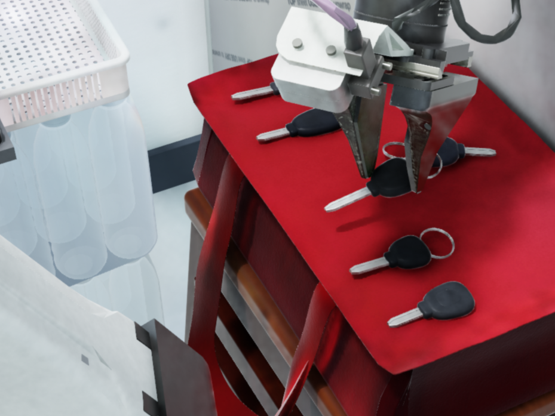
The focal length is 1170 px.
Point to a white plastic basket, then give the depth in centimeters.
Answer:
(113, 89), 110.9 centimeters

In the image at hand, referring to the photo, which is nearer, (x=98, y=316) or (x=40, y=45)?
(x=98, y=316)

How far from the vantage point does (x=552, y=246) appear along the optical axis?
77.3cm

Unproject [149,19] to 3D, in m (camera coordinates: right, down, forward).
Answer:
(-0.163, -0.238, 1.481)

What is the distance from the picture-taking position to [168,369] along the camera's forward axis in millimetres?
516

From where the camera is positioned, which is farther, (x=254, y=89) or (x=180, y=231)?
(x=180, y=231)

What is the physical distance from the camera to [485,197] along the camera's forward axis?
80.7cm

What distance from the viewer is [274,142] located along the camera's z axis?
33.48 inches

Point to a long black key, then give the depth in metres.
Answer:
[302,128], 0.851 metres

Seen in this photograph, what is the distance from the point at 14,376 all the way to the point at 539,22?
496 millimetres

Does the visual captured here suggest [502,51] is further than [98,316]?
Yes

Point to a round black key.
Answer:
[393, 175]

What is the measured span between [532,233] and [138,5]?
80.7 centimetres

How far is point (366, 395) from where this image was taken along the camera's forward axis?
2.481ft

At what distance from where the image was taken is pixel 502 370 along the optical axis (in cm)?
76.0

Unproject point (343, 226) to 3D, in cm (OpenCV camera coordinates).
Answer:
(4.5, 1.2, 78.7)

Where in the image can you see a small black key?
(417, 251)

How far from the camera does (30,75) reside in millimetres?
1148

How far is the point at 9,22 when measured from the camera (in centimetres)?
120.9

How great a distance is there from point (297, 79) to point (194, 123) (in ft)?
3.322

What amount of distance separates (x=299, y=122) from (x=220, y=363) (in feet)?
0.855
